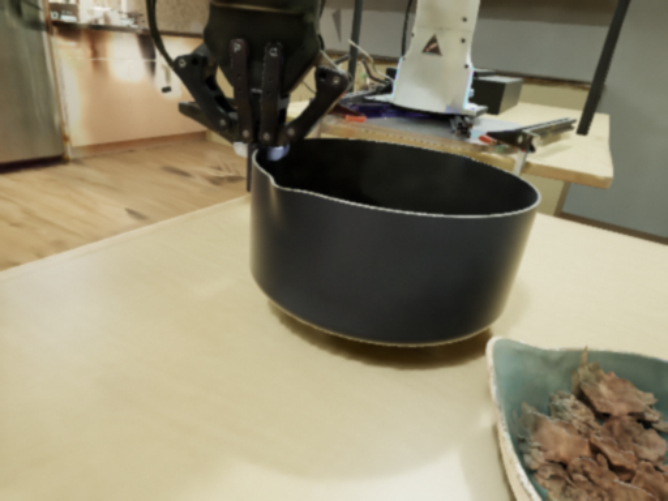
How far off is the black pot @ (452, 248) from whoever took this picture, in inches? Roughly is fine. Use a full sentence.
The black pot @ (452, 248) has a depth from the camera of 10 inches.
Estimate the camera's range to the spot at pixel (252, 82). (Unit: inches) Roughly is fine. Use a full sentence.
Looking through the camera, the spot at pixel (252, 82) is about 12 inches away.
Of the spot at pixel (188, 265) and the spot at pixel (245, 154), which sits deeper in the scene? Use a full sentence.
Of the spot at pixel (188, 265) and the spot at pixel (245, 154), the camera is farther from the spot at pixel (188, 265).
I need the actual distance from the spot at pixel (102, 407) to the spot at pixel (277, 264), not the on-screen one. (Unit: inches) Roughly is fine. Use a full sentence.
Measured point to point, the spot at pixel (102, 407) and the spot at pixel (277, 264) are 5 inches apart.
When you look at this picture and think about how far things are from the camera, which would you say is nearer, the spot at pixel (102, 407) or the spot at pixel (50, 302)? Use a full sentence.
Between the spot at pixel (102, 407) and the spot at pixel (50, 302), the one that comes first in depth is the spot at pixel (102, 407).
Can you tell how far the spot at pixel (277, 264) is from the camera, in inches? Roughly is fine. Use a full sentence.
The distance from the camera to the spot at pixel (277, 264) is 11 inches.
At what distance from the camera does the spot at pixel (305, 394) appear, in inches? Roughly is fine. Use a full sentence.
From the viewpoint of this photo, the spot at pixel (305, 394) is 11 inches away.
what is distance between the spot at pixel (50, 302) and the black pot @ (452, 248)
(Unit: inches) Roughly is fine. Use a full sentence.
Measured point to point, the spot at pixel (50, 302) and the black pot @ (452, 248) are 11 inches apart.
